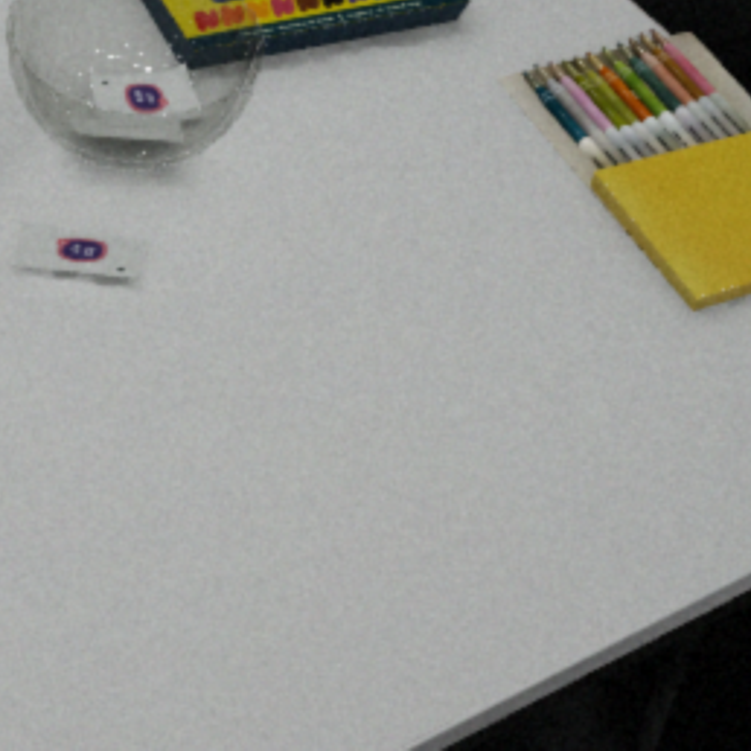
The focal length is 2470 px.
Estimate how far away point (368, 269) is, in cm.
117.0
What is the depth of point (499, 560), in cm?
104.5
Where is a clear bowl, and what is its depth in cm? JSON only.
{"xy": [50, 62], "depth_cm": 123.2}
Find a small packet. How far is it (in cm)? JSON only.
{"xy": [77, 251], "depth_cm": 115.0}
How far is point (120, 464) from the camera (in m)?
1.059
